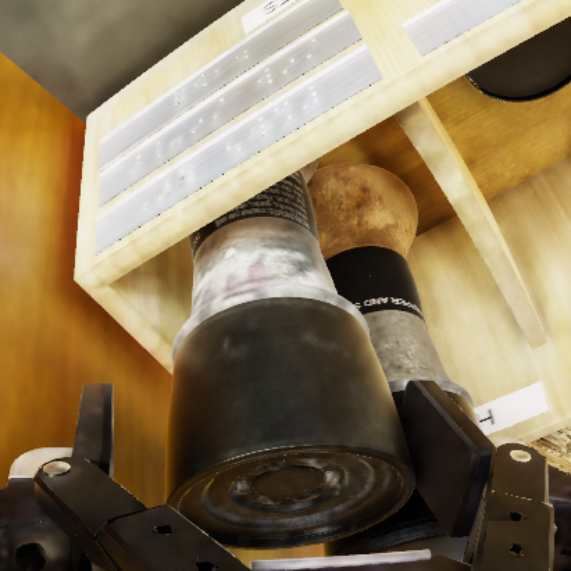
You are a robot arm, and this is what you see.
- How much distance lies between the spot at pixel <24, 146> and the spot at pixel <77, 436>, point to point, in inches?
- Approx. 4.5 in.
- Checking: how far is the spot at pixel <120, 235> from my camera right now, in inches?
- Approx. 7.2 in.
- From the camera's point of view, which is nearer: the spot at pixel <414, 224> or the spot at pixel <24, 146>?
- The spot at pixel <24, 146>.
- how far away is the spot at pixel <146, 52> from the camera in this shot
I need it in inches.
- Approx. 9.1 in.
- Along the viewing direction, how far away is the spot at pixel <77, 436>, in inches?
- Approx. 4.9 in.
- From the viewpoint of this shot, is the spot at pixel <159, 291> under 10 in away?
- Yes.
